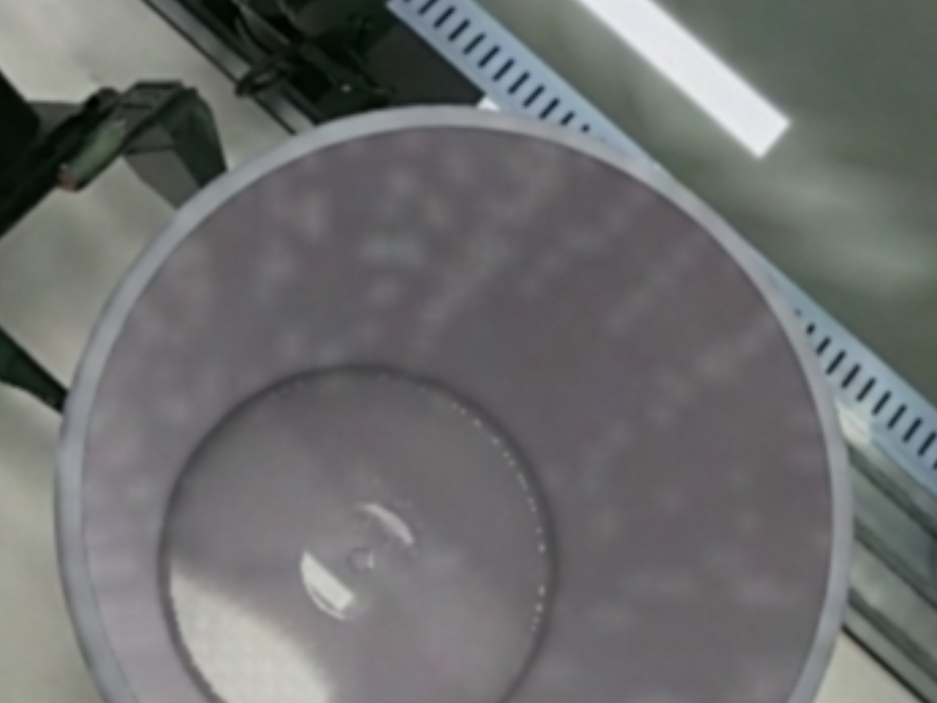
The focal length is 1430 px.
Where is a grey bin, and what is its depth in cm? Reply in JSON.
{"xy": [525, 674], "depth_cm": 69.1}
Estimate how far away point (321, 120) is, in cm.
74.3
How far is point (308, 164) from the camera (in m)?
0.464
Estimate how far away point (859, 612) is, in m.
0.752
